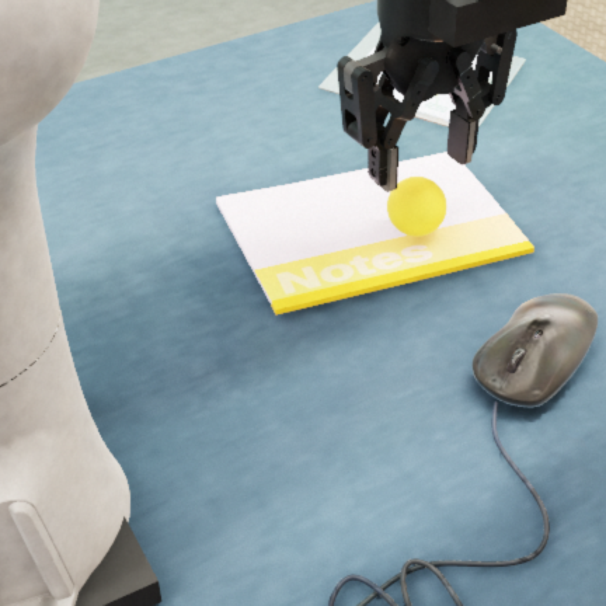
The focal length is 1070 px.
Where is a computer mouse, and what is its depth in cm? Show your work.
Pixel: (542, 358)
Opposite edges: (509, 321), (570, 378)
Apparent size = √((570 - 509)² + (378 - 321)²) = 83 px
Real size ≈ 5.5 cm
Depth = focal length × real size / apparent size = 1070 × 5.5 / 83 = 70.9 cm
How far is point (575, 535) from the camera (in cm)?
61.5
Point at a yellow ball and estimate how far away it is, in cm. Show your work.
Pixel: (407, 208)
Opposite edges: (417, 176), (417, 237)
Apparent size = 237 - 176 = 61 px
Real size ≈ 4.5 cm
Depth = focal length × real size / apparent size = 1070 × 4.5 / 61 = 78.9 cm
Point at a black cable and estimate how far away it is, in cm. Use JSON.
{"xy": [523, 479], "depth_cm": 64.1}
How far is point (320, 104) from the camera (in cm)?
97.5
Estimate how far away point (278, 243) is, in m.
0.802
